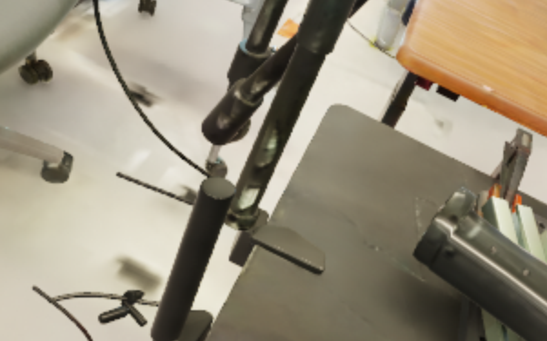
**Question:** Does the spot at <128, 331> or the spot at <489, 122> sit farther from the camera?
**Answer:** That's the spot at <489, 122>.

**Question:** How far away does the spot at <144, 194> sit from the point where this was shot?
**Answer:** About 1.351m.

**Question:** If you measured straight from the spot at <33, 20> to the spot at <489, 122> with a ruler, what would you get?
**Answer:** roughly 1.606m

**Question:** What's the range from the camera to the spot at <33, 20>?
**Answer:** I'd say 0.858m.

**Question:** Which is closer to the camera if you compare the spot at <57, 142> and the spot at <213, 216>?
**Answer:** The spot at <213, 216> is closest.

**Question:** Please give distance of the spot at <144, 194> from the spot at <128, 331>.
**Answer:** Best guess: 0.339m.

